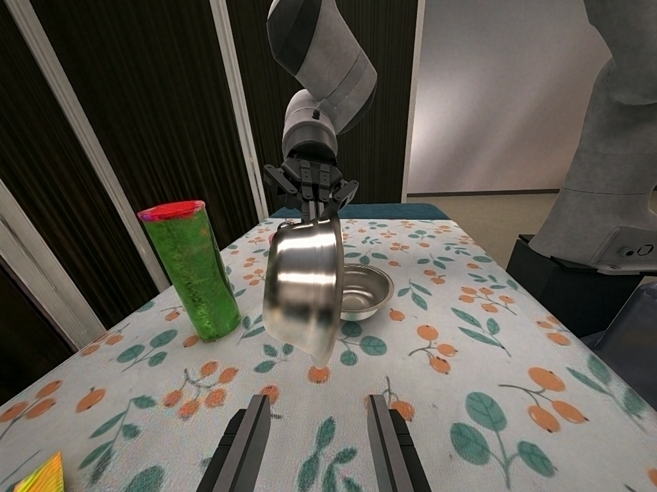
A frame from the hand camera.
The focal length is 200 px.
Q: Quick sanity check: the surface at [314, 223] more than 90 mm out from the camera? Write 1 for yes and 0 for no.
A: 1
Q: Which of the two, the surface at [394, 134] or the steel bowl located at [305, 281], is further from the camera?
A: The surface at [394, 134] is the farther one.
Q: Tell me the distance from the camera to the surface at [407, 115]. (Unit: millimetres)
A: 1223 mm from the camera.
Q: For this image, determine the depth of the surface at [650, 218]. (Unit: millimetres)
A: The depth is 365 mm.
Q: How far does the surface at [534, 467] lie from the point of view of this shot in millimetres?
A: The surface at [534, 467] sits about 168 mm away.
